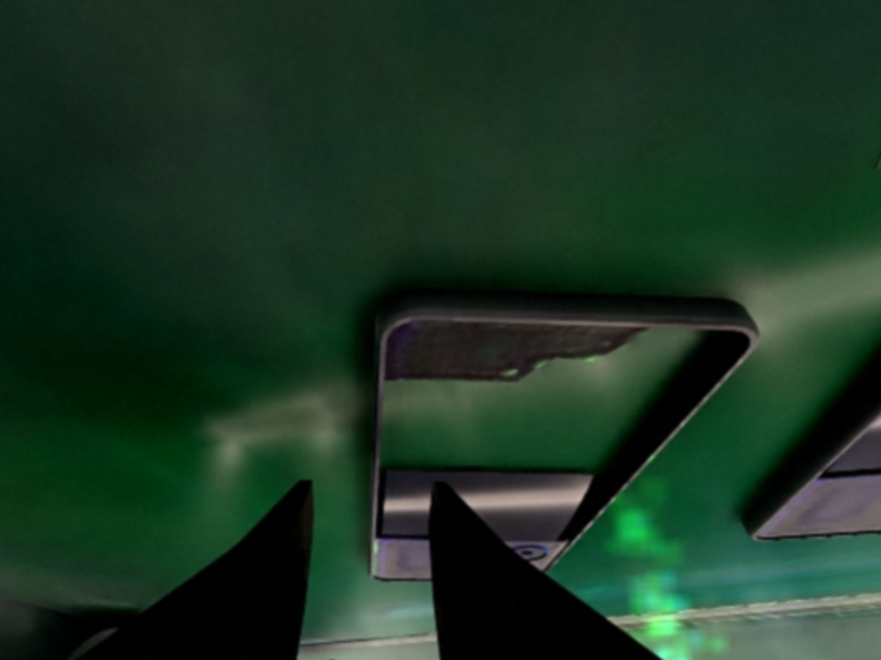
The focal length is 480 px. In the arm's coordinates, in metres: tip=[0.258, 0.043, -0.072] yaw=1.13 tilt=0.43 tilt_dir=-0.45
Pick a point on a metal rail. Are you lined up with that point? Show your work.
Metal rail: at (668, 616)
Spot straight below the gripper: (373, 440)
Offset right in the picture ≈ 0.186 m
Offset up in the picture ≈ -0.211 m
Picture right, in the arm's axes = (cos(yaw), sin(yaw)) = (cos(1.13), sin(1.13)) = (0.427, 0.904)
Picture up, in the arm's axes = (-sin(yaw), cos(yaw)) = (-0.904, 0.427)
Move = offset right × picture right + offset up × picture up = 0.186 × (0.427, 0.904) + (-0.211) × (-0.904, 0.427) = (0.270, 0.078) m
Target = tip + move = (0.258, 0.043) + (0.270, 0.078) = (0.528, 0.121) m
Length of the move = √(0.270² + 0.078²) = 0.281 m
Lined up (within 0.02 m)? 0.281 ≥ 0.02, so no
